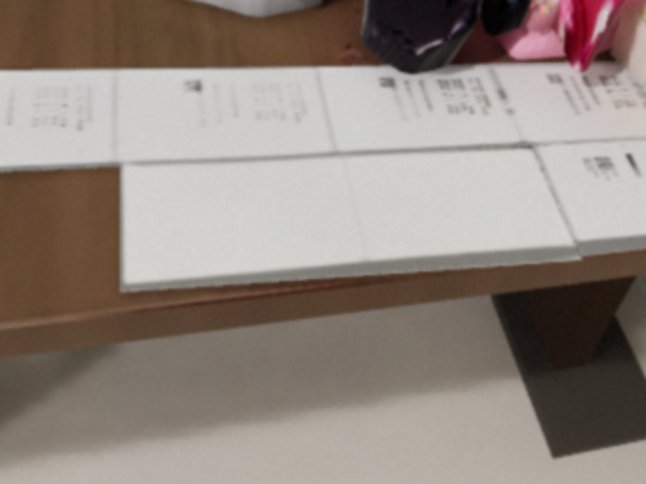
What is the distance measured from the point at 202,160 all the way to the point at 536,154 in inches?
9.89

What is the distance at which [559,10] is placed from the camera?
66.0cm

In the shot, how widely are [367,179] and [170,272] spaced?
15.4cm

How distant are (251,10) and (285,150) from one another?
167 mm

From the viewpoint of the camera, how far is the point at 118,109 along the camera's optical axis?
61.2cm

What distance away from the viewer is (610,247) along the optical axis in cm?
55.5

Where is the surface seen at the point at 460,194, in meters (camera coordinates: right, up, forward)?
(0.101, 0.035, 0.580)

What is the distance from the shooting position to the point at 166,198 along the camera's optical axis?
22.02 inches

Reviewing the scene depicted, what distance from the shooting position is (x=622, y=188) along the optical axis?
0.595m

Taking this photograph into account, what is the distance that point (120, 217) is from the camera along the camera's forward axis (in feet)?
1.793

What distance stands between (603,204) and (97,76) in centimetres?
39.0

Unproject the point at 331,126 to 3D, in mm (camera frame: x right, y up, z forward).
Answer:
(8, 89, 617)

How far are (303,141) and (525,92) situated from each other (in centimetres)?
20.0

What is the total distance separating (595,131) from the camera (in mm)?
636

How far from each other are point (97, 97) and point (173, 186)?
105 millimetres

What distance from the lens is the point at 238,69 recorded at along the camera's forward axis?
2.138ft

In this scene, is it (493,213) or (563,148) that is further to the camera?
(563,148)

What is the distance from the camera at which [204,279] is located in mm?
518

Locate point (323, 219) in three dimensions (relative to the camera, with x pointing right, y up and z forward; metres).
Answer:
(0.003, 0.016, 0.556)
